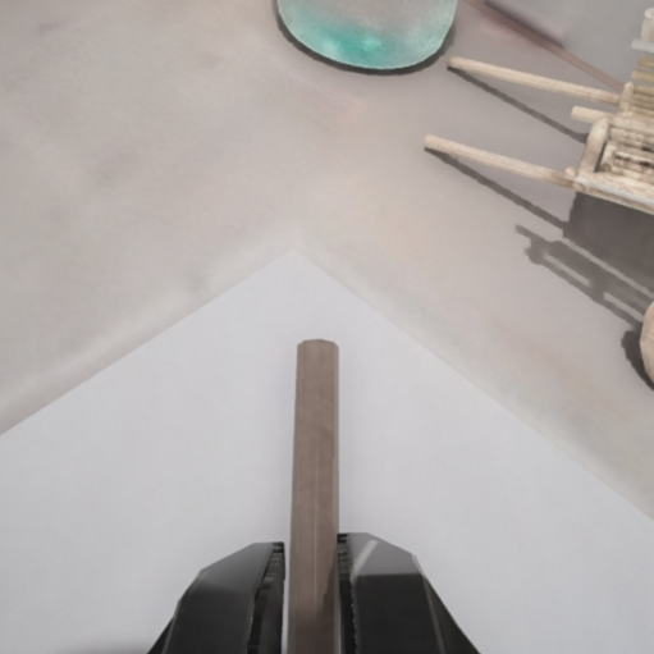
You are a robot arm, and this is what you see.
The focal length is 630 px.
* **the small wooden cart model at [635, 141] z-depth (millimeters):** 172
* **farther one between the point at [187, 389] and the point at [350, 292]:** point at [350, 292]
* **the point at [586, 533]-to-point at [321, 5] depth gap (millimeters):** 70
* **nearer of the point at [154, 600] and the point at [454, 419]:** point at [154, 600]
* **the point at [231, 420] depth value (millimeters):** 130
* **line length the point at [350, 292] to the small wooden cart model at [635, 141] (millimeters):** 91
